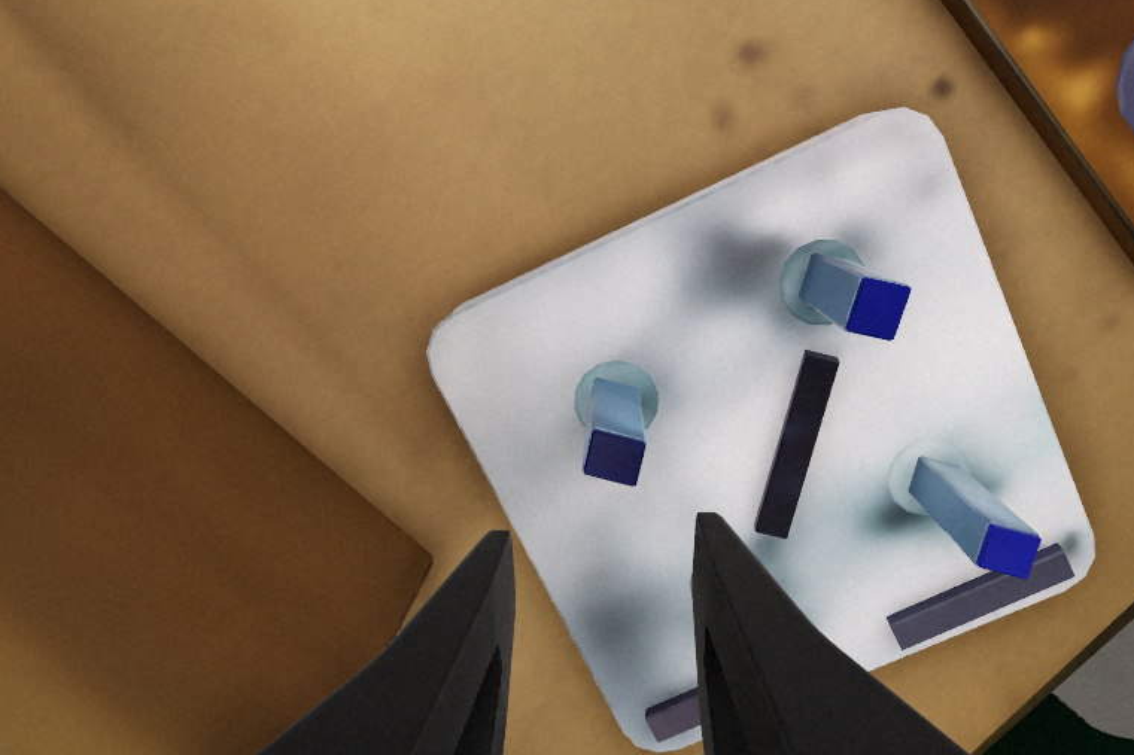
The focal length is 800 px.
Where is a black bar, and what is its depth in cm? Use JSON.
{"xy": [796, 460], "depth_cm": 21.3}
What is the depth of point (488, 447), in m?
0.217
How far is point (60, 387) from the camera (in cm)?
19.0
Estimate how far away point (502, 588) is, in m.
0.101
